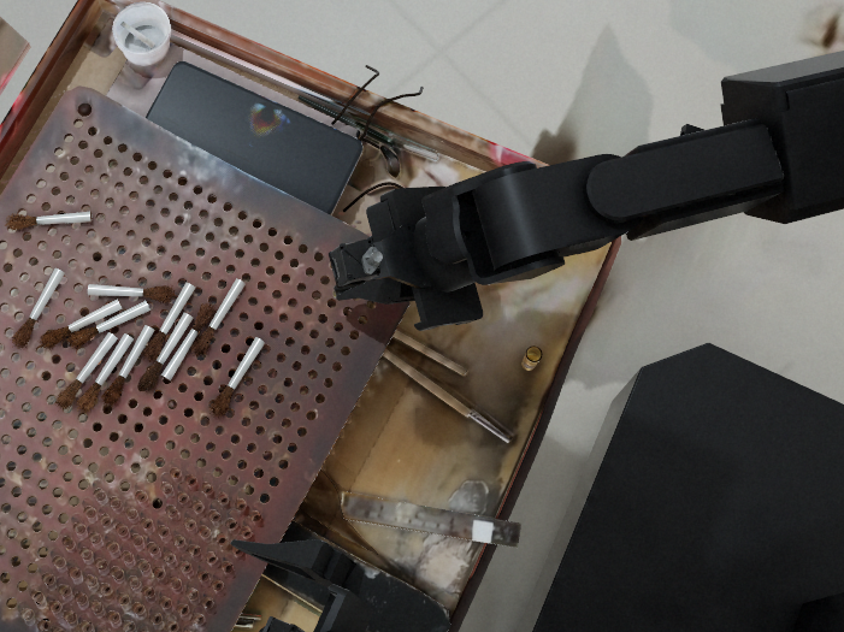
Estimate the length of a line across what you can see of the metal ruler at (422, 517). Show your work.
Physical size ≈ 14.2 cm
Opposite edges: (340, 504), (520, 534)
Apparent size = √((520 - 340)² + (534 - 504)²) = 182 px
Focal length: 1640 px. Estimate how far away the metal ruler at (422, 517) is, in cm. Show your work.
Depth = focal length × physical size / apparent size = 1640 × 14.2 / 182 = 128.0 cm
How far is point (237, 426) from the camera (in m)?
1.239
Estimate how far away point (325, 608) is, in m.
1.106
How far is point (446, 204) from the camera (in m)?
1.146
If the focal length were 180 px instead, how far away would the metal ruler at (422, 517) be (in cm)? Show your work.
Depth = focal length × physical size / apparent size = 180 × 14.2 / 182 = 14.0 cm
